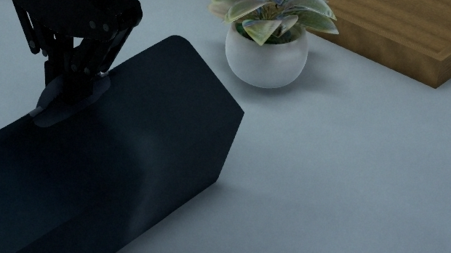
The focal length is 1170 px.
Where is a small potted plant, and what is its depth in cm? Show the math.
Pixel: (268, 46)
Edge pixels: (225, 49), (327, 5)
Size in the image = sqrt((327 - 225)^2 + (49 - 5)^2) = 111 px
Physical size: about 8.6 cm
Distance = focal length * physical size / size in the image = 1170 * 8.6 / 111 = 90.6 cm
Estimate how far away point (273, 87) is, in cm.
88.2
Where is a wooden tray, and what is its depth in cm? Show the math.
Pixel: (427, 68)
Edge pixels: (370, 59), (383, 30)
Size in the image = sqrt((383 - 370)^2 + (59 - 30)^2) = 32 px
Physical size: about 2.6 cm
Distance = focal length * physical size / size in the image = 1170 * 2.6 / 32 = 95.1 cm
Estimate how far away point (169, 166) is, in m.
0.702
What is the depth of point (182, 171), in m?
0.723
